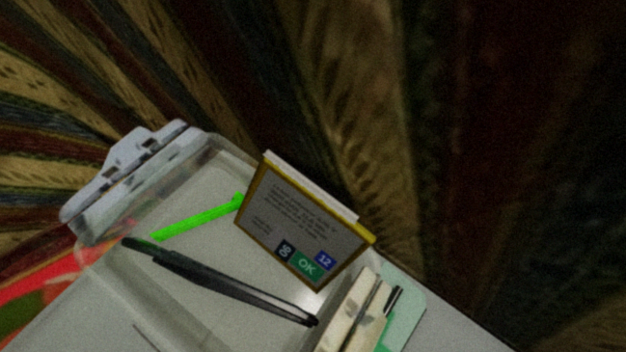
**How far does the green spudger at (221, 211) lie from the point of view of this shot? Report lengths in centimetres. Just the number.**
19.0

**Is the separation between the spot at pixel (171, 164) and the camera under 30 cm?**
yes

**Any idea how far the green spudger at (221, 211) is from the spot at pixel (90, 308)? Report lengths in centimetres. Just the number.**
10.8

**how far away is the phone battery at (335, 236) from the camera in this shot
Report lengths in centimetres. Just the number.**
15.5

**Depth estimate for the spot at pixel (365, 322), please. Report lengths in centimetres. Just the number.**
12.8

